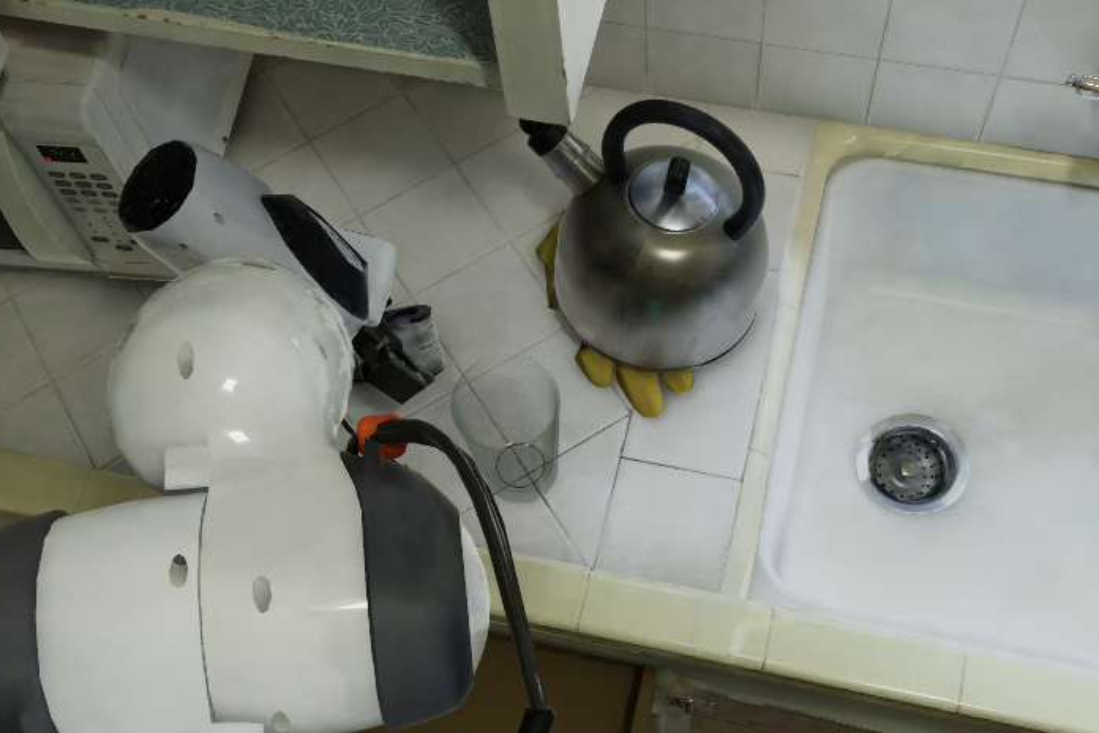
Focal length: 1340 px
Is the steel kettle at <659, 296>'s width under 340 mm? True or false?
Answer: True
